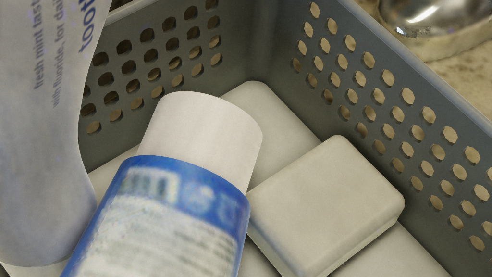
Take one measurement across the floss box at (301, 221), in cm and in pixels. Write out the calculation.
Actual size ≈ 4.7 cm
Endpoints: (262, 252), (374, 166)
Size in the image = sqrt((374 - 262)^2 + (252 - 166)^2) = 141 px
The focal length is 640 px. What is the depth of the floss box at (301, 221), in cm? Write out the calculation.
Distance from the camera = focal length * actual size / size in the image = 640 * 4.7 / 141 = 21.3 cm
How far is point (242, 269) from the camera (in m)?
0.209
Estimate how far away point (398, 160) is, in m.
0.239
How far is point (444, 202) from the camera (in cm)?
20.0
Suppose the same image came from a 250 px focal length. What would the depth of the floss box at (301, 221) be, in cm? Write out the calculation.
Distance from the camera = focal length * actual size / size in the image = 250 * 4.7 / 141 = 8.3 cm
